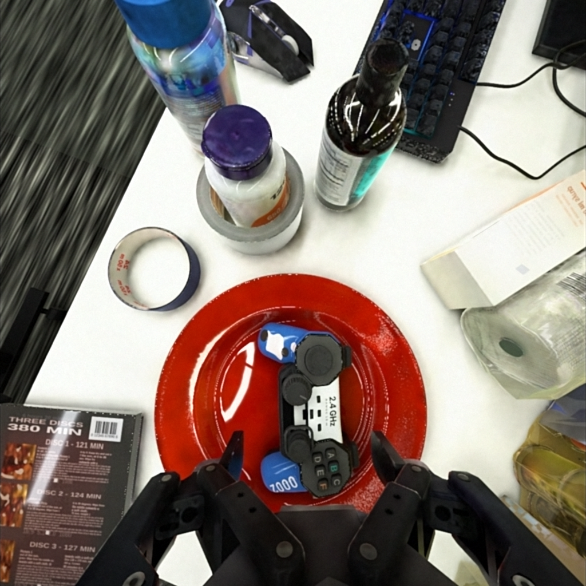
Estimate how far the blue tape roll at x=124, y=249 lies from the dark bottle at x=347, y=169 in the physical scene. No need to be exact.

24 centimetres

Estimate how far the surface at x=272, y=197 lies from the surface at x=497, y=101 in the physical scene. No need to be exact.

31 centimetres

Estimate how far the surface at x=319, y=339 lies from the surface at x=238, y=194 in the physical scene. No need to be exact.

14 centimetres

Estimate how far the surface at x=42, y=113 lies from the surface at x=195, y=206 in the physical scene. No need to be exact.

152 centimetres

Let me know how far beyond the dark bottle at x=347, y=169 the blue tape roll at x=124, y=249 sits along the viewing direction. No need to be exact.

6 centimetres

